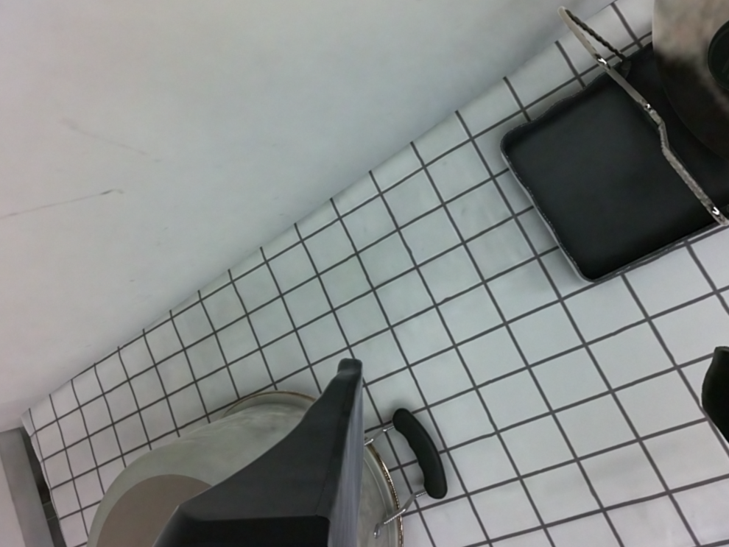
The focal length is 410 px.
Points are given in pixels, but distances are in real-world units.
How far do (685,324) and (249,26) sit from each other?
34.9 centimetres

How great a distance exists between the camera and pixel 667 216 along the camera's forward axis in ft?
1.018

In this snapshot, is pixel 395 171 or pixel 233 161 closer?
pixel 233 161

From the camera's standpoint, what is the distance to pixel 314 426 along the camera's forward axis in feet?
0.261

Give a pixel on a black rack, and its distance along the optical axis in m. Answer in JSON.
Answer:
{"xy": [614, 145], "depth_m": 0.325}

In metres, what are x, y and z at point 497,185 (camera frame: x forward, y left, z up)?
(0.359, -0.115, 0.077)

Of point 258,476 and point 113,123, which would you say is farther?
point 113,123

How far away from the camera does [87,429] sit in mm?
528

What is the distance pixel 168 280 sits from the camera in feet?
1.345

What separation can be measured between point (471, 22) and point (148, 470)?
37.4 centimetres

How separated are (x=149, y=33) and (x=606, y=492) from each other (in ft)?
1.357

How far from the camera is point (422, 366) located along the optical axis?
37.6 cm

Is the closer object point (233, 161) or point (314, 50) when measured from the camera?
point (314, 50)

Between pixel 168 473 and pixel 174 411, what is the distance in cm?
21.5

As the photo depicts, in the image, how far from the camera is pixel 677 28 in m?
0.250

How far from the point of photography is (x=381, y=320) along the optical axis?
392 mm

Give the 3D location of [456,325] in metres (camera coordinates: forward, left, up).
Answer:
(0.366, -0.082, -0.046)

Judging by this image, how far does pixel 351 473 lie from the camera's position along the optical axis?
84mm
